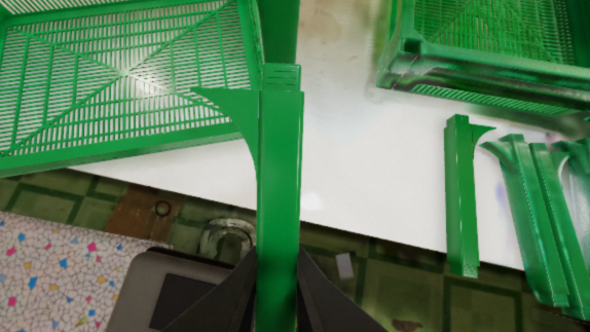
Point <139, 60> and the green leg post @ <267, 122> differ in depth, and the closer of them is the green leg post @ <267, 122>.
The scene depth at point <520, 108> is 28 cm.
Of point <403, 25> and point <83, 9>, the one sitting further away is point <83, 9>.
When point <280, 161> and point <170, 63> are compared by camera distance, the farther is point <170, 63>.
